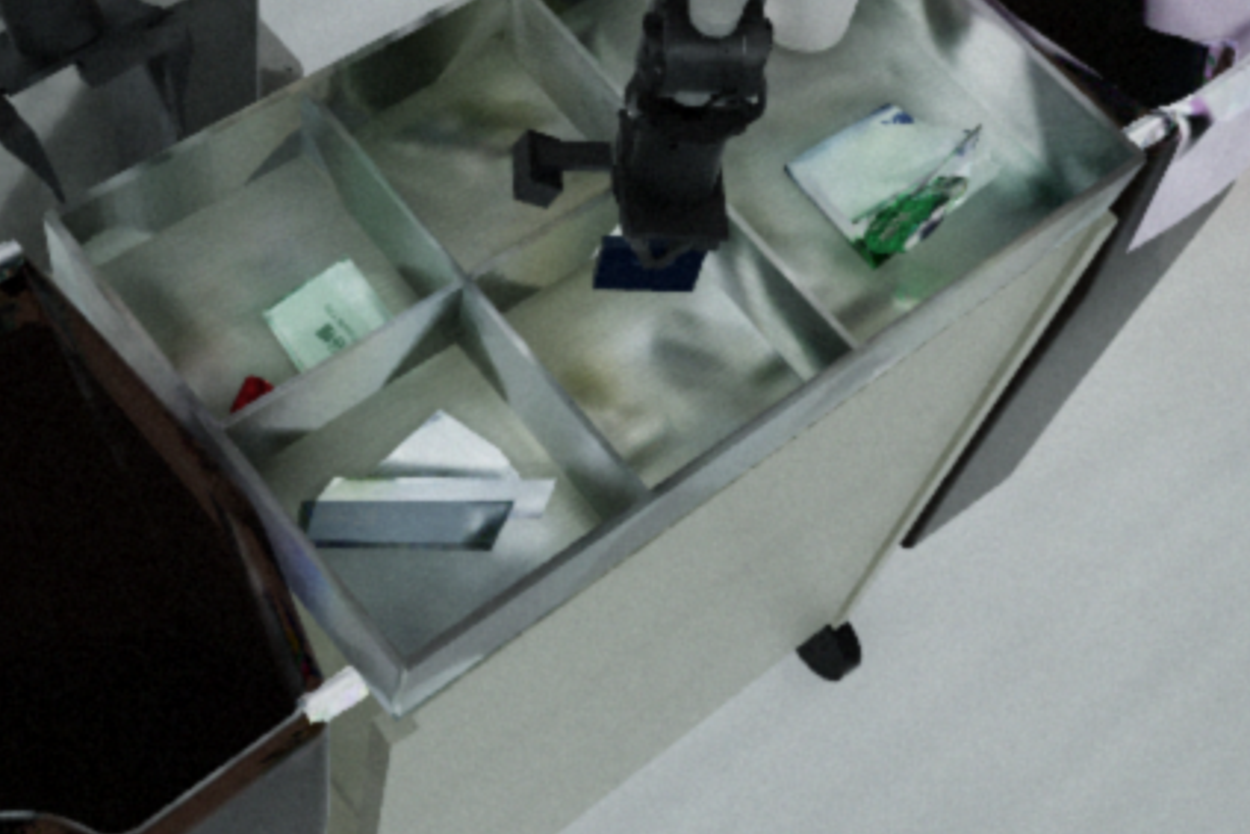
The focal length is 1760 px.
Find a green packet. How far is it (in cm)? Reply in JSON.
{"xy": [933, 207], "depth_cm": 139.6}
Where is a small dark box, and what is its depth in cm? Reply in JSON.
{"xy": [608, 269], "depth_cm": 123.6}
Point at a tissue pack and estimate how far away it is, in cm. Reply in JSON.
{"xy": [835, 169], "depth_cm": 145.9}
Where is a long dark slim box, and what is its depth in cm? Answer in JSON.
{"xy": [340, 526], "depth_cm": 124.3}
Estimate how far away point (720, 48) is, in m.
1.022
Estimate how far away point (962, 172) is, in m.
1.466
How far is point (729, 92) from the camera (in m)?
1.038
